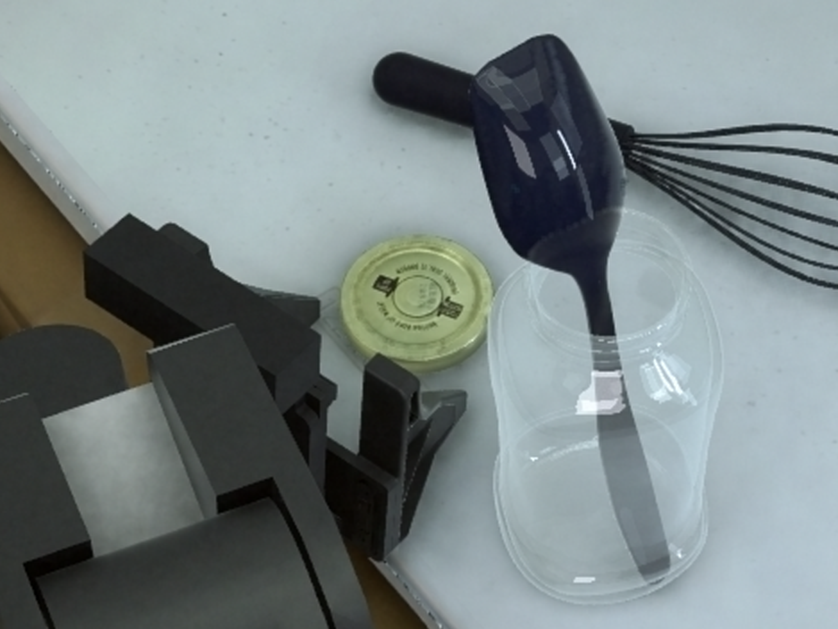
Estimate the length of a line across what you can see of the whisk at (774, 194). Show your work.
Physical span: about 5.7 cm
Edge pixels: (754, 255), (797, 125)
Span in the image = sqrt((797 - 754)^2 + (255 - 125)^2) = 137 px
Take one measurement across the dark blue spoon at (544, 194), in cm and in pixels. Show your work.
Physical span: about 5.1 cm
Edge pixels: (493, 209), (625, 171)
Span in the image = sqrt((625 - 493)^2 + (209 - 171)^2) = 137 px
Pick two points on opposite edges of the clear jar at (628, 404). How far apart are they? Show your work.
Physical span: about 8.1 cm
Edge pixels: (497, 410), (717, 401)
Span in the image = sqrt((717 - 497)^2 + (410 - 401)^2) = 220 px
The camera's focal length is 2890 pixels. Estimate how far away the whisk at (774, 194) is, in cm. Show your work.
Depth = focal length * physical span / span in the image = 2890 * 5.7 / 137 = 120.2 cm
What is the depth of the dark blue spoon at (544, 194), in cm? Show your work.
Depth = focal length * physical span / span in the image = 2890 * 5.1 / 137 = 107.6 cm
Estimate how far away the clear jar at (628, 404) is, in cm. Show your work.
Depth = focal length * physical span / span in the image = 2890 * 8.1 / 220 = 106.4 cm
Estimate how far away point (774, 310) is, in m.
1.218
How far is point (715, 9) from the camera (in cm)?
130.9
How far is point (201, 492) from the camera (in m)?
0.803
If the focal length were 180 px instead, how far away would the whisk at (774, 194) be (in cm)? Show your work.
Depth = focal length * physical span / span in the image = 180 * 5.7 / 137 = 7.5 cm
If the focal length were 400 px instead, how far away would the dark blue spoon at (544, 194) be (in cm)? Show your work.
Depth = focal length * physical span / span in the image = 400 * 5.1 / 137 = 14.9 cm
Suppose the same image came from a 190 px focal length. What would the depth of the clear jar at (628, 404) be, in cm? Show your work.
Depth = focal length * physical span / span in the image = 190 * 8.1 / 220 = 7.0 cm
